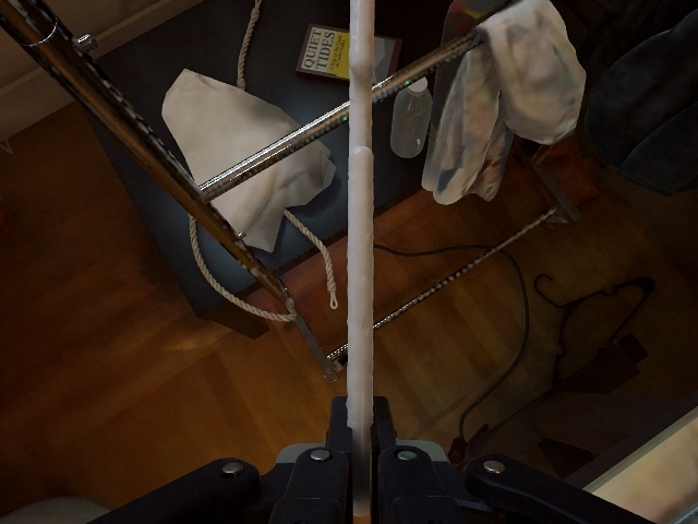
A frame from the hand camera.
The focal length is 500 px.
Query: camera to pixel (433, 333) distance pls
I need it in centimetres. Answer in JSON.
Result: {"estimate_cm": 129.2}
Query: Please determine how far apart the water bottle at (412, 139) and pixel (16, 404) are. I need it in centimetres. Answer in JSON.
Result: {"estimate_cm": 119.5}
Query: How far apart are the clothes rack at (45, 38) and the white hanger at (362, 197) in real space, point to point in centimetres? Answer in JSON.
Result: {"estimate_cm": 20.6}
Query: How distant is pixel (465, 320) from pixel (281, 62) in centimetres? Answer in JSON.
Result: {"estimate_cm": 75.8}
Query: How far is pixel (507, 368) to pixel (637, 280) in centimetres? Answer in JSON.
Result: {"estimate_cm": 41.1}
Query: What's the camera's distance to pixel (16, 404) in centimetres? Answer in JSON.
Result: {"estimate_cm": 128.5}
